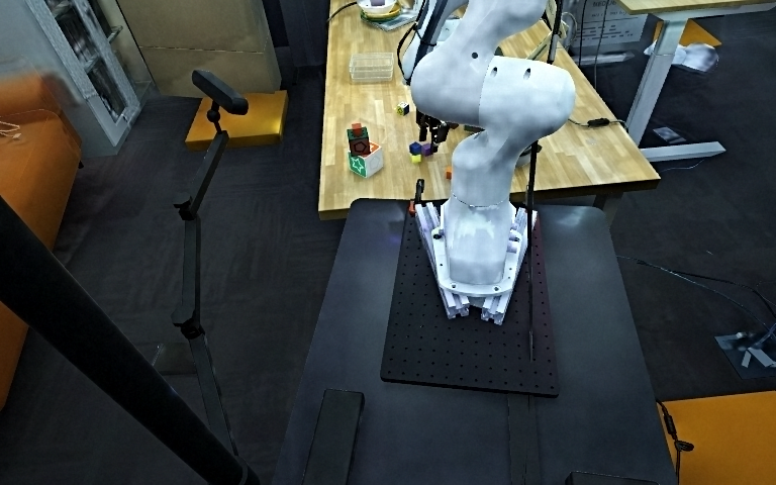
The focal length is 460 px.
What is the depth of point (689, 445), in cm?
143.8
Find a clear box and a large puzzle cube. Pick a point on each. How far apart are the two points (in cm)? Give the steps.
Clear box: at (364, 63), depth ~ 165.3 cm
Large puzzle cube: at (370, 165), depth ~ 128.0 cm
Difference across the image ~ 42.9 cm
Depth difference = 165.3 - 128.0 = 37.3 cm
Distance = sqrt(difference across the image**2 + depth difference**2) = sqrt(42.9**2 + 37.3**2) = 56.8 cm
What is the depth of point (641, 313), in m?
1.791
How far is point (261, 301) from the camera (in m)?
1.959
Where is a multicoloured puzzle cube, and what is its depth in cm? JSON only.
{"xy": [359, 149], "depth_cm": 124.3}
